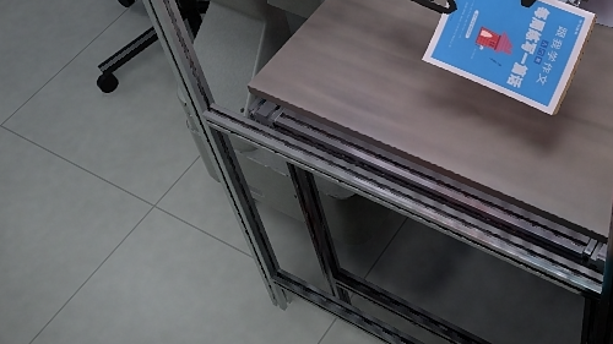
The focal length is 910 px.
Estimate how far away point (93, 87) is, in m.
2.649
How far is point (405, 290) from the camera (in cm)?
209.7
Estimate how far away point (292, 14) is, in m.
1.907
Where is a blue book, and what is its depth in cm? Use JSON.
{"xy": [486, 38], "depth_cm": 136.0}
